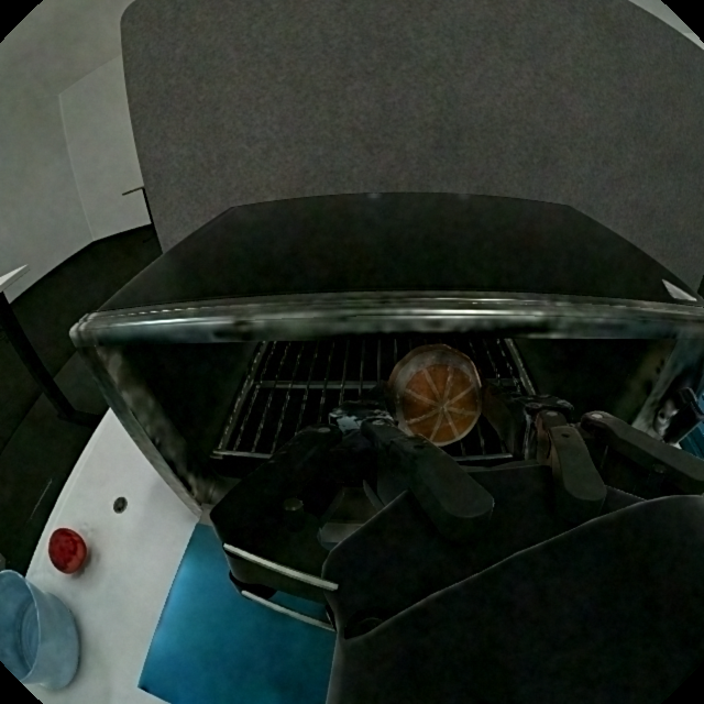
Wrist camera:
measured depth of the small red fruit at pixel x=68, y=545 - 17.7 centimetres
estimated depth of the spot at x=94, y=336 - 12.4 centimetres
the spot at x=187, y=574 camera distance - 16.4 centimetres
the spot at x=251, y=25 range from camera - 26.6 centimetres
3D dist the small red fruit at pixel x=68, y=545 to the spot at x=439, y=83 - 68.0 centimetres
